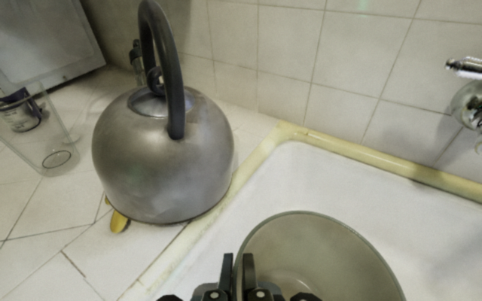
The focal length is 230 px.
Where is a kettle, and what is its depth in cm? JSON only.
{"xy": [141, 154], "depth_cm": 23.6}
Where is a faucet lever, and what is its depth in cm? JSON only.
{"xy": [471, 71], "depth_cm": 21.0}
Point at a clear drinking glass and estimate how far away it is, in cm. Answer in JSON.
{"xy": [38, 142], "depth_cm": 32.9}
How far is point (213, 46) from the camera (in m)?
0.468
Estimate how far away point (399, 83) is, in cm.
32.4
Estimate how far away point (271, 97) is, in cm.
46.1
